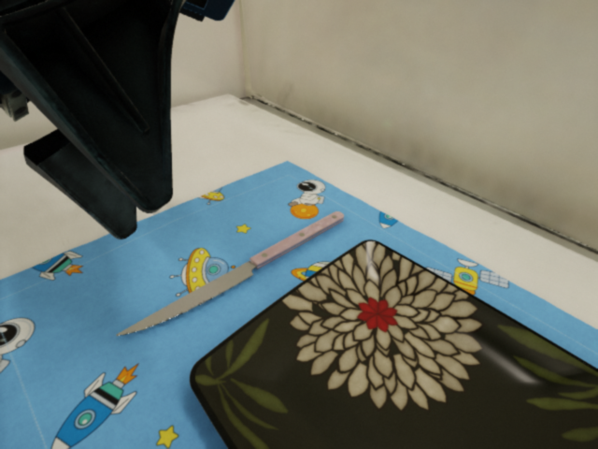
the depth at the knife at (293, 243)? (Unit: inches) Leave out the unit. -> 13.6
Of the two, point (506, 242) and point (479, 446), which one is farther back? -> point (506, 242)
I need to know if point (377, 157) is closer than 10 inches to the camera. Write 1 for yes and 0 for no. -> 0
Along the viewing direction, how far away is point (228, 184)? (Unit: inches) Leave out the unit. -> 17.1
